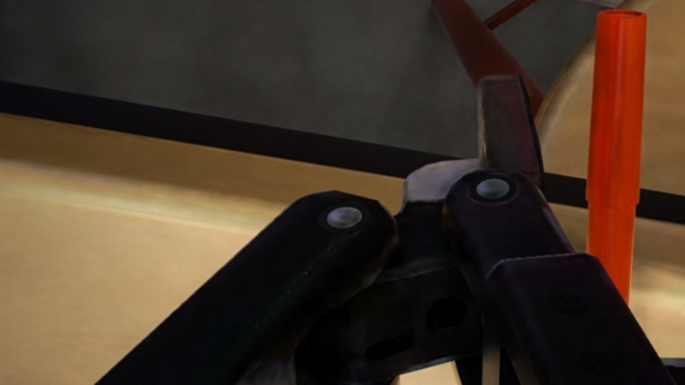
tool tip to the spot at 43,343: 0.133 m
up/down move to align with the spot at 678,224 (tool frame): Down 0.057 m
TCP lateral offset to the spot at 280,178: Left 0.065 m
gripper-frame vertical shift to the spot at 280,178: Down 0.036 m
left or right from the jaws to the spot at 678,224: Right
